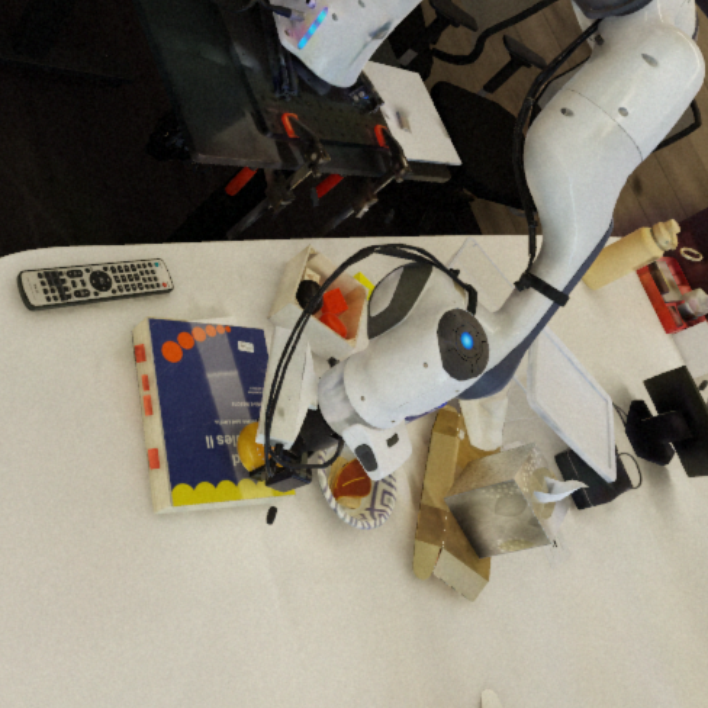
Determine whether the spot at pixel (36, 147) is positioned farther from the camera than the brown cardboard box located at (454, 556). yes
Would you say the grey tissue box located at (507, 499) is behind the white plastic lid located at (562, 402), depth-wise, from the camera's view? no
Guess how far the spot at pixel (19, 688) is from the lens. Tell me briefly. The camera is 66.5cm from the spot at pixel (19, 688).
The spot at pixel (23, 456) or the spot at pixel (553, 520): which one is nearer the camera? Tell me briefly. Going with the spot at pixel (23, 456).
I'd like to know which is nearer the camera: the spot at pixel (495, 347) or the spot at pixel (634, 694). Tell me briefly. The spot at pixel (495, 347) is nearer the lens.
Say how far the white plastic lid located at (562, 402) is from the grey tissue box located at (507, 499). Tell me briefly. roughly 36.1cm
